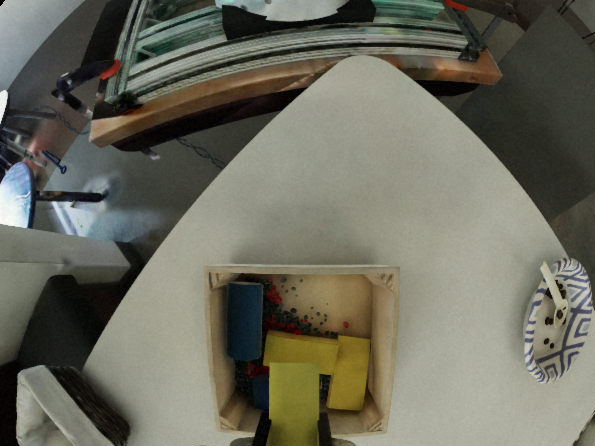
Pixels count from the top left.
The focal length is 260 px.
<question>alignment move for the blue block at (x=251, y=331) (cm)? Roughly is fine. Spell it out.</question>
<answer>left: three centimetres, up: five centimetres</answer>
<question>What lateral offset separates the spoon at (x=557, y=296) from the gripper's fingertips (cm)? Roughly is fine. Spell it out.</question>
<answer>right: twenty-nine centimetres</answer>
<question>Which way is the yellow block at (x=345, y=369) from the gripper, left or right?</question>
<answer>right</answer>
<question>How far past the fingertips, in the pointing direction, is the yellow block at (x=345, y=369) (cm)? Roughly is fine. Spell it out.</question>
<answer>seven centimetres</answer>
